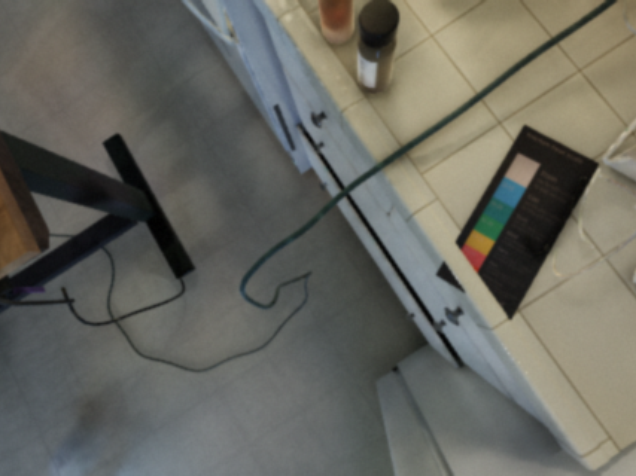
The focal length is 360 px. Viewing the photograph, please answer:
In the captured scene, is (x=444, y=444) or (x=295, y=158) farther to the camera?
(x=295, y=158)

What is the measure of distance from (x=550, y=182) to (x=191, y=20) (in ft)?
5.353

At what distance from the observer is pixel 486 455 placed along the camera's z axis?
1.710 ft

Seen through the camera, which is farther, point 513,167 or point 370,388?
point 370,388

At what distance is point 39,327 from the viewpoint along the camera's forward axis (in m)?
1.460

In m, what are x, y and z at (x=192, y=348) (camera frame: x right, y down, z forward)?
(-0.476, 0.422, 1.381)

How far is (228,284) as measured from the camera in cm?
139.3

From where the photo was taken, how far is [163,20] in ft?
5.106

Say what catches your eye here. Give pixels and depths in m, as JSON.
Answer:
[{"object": "black card", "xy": [533, 168], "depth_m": 0.423}]

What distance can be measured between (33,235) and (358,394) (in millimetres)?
1075

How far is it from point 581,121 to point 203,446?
1.482 meters

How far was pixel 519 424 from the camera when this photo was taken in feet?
1.778

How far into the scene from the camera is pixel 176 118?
1.497 m

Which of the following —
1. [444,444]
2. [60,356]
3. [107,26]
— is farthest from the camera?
[107,26]

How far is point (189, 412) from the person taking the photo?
1355 millimetres

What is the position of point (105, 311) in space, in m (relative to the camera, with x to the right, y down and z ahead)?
(-0.842, 0.291, 1.437)

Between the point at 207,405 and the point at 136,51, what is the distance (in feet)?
4.876

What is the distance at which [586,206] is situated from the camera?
0.414 m
